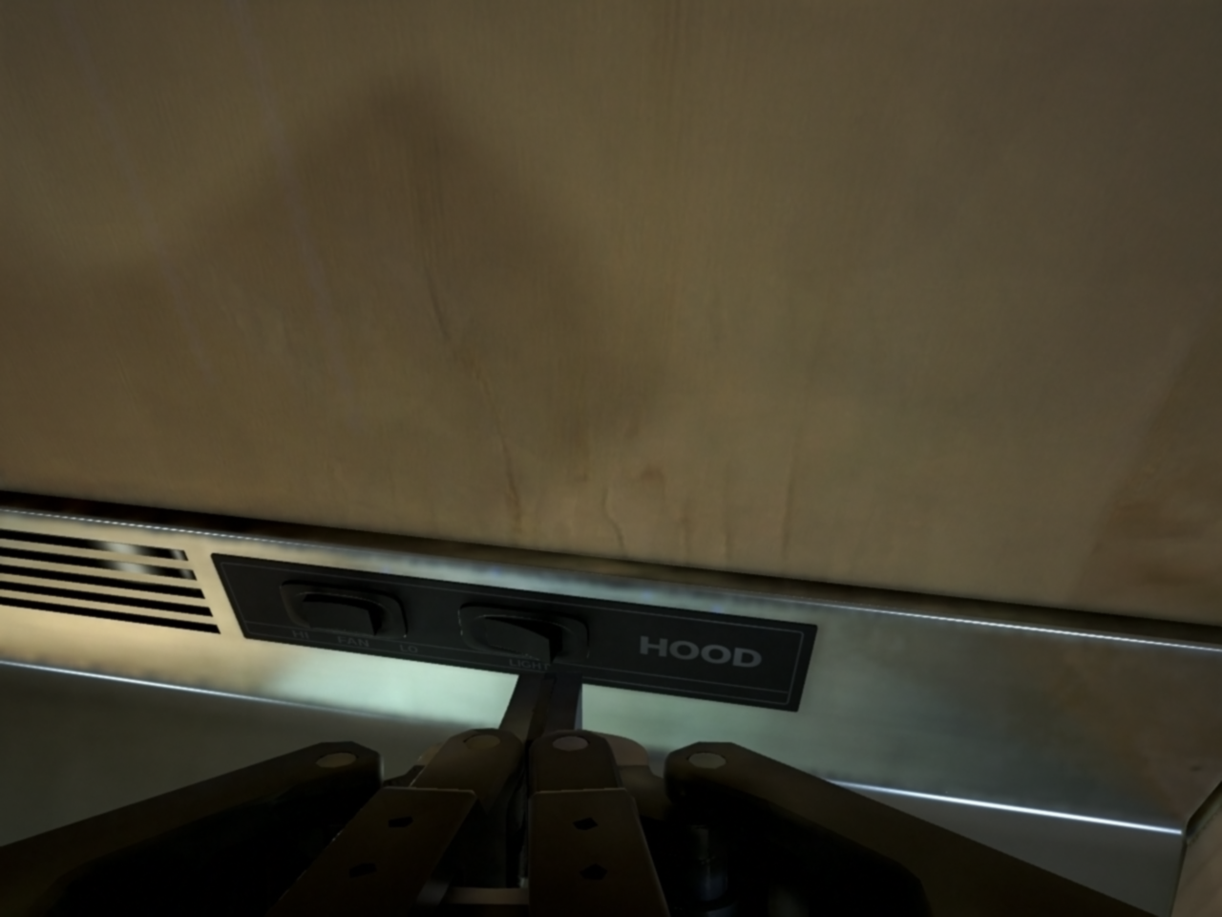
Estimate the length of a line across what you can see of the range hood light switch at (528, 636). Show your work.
Physical span: about 1.9 cm
Opposite edges: (485, 621), (559, 647)
Apparent span = sqrt((559 - 485)^2 + (647 - 621)^2) = 78 px
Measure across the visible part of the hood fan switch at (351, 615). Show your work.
Physical span: about 1.8 cm
Opposite edges: (304, 610), (377, 619)
Apparent span = sqrt((377 - 304)^2 + (619 - 610)^2) = 74 px
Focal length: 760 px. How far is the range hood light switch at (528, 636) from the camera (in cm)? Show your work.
Depth = focal length * physical span / apparent span = 760 * 1.9 / 78 = 18.5 cm
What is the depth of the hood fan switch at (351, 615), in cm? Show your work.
Depth = focal length * physical span / apparent span = 760 * 1.8 / 74 = 18.5 cm
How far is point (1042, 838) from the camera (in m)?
0.188
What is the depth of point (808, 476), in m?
0.150
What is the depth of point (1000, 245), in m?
0.119
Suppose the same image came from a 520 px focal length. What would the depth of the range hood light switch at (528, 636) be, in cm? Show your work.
Depth = focal length * physical span / apparent span = 520 * 1.9 / 78 = 12.7 cm
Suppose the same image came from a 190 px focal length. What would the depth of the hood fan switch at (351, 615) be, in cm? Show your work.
Depth = focal length * physical span / apparent span = 190 * 1.8 / 74 = 4.6 cm
